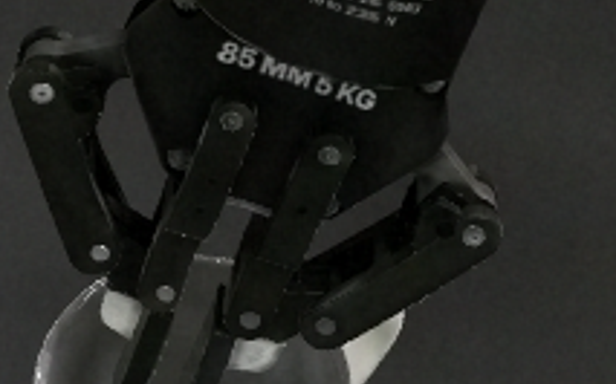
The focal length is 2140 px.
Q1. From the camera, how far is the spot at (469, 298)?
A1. About 29.4 in.

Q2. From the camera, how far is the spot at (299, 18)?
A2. About 19.1 in.

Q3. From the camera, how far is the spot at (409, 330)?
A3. About 29.0 in.

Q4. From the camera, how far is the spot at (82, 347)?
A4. About 23.7 in.

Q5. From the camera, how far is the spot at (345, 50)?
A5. About 19.3 in.

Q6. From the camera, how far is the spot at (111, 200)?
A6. About 22.0 in.

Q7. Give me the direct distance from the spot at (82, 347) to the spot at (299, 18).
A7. About 6.1 in.

